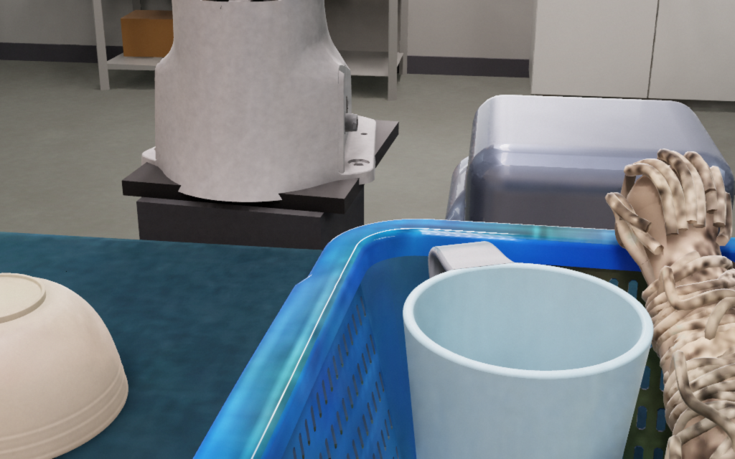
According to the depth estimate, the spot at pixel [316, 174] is 28.7 inches from the camera.
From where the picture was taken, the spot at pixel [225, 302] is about 22.7 inches away.
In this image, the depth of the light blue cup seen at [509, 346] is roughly 14.7 inches.
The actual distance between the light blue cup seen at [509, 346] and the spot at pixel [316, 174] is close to 14.8 inches.
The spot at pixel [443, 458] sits 12.7 inches from the camera.
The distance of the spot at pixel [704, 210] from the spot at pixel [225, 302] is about 11.9 inches.
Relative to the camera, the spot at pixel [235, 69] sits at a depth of 27.3 inches.
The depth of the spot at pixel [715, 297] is 13.4 inches.
